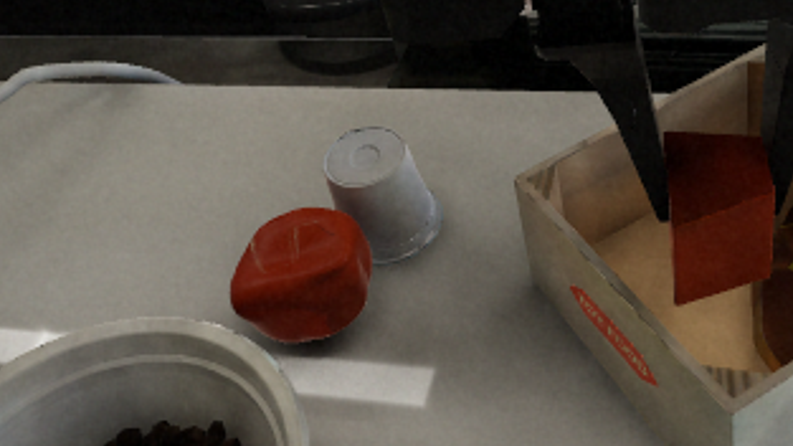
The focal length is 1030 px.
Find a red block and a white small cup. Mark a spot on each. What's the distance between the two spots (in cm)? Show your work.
Red block: at (723, 181), depth ≈ 31.7 cm
White small cup: at (355, 173), depth ≈ 43.8 cm
Offset in the image plane ≈ 13.2 cm
Depth offset = 43.8 − 31.7 = 12.1 cm
Total distance = √(offset in the image plane² + depth offset²) = √(13.2² + 12.1²) = 17.9 cm
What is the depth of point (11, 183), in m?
0.545
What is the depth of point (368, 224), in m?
0.445
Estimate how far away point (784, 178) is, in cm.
32.0
